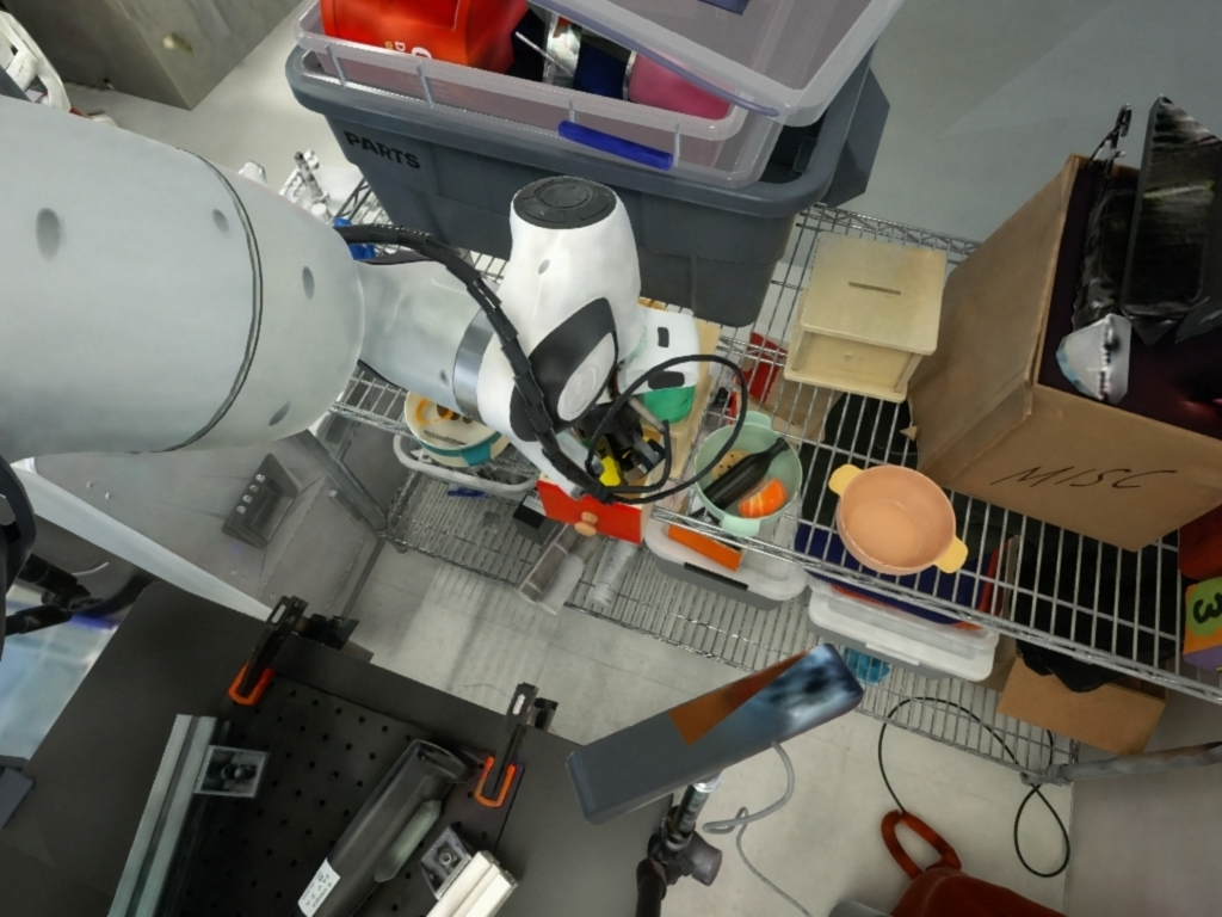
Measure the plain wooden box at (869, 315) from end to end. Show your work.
Real size ~ 18.3 cm
Edge pixels: (853, 392), (885, 241)
Size in the image = sqrt((885 - 853)**2 + (392 - 241)**2) = 154 px
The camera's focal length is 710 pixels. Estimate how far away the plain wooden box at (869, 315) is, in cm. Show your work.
Depth = focal length * real size / size in the image = 710 * 18.3 / 154 = 84.4 cm
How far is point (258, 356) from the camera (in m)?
0.244
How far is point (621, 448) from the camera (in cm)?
68.7
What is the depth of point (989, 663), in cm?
112.8
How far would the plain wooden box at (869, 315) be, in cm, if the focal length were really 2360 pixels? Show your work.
Depth = focal length * real size / size in the image = 2360 * 18.3 / 154 = 280.4 cm
